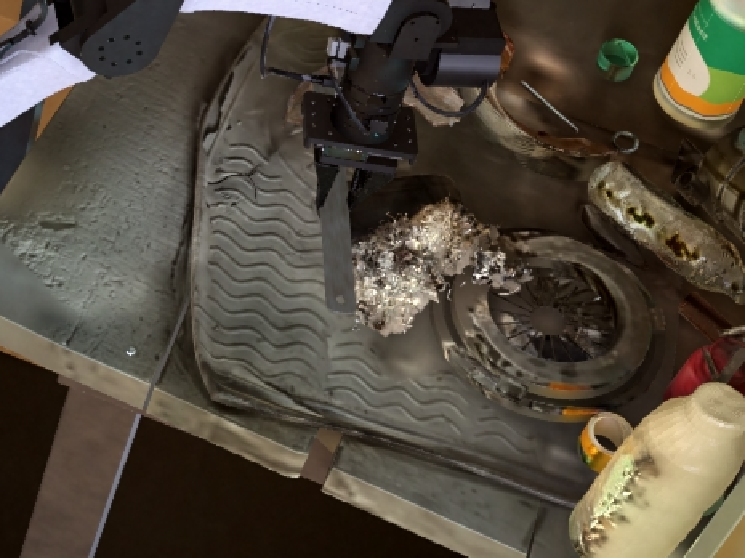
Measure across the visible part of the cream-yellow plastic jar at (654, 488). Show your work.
Real span ≈ 9.4 cm
Endpoints: (613, 454), (696, 523)
Apparent span = sqrt((696 - 613)^2 + (523 - 454)^2) = 108 px
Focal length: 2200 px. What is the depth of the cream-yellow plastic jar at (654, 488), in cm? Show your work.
Distance = focal length * real span / apparent span = 2200 * 9.4 / 108 = 191.5 cm
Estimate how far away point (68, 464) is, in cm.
221.6
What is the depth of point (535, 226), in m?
2.213
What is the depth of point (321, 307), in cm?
206.9
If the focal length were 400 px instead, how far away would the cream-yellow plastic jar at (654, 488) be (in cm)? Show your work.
Distance = focal length * real span / apparent span = 400 * 9.4 / 108 = 34.8 cm
